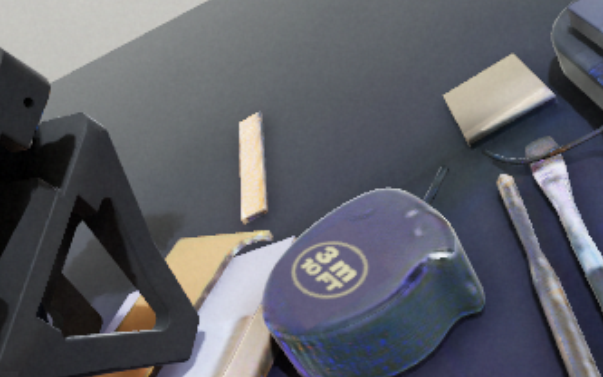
the paintbrush near <560, 187> depth:
10.0 inches
the tan wooden strip near <248, 165> camera distance:
14.7 inches
the thin wooden stick near <585, 374> depth:
7.7 inches
depth order the spot at pixel <156, 363> vs the small beige square near <506, 86> - farther:
The small beige square near <506, 86>
farther object (the spot at pixel <317, 345> | the spot at pixel <109, 118>):
The spot at pixel <109, 118>
relative depth the spot at pixel <200, 73> wrt the spot at pixel <515, 153>:
8.6 inches
the spot at pixel <513, 84> distance to camera:
12.6 inches
farther from camera (the dark tape measure near <411, 267> vs the spot at pixel <22, 280>):
The dark tape measure near <411, 267>
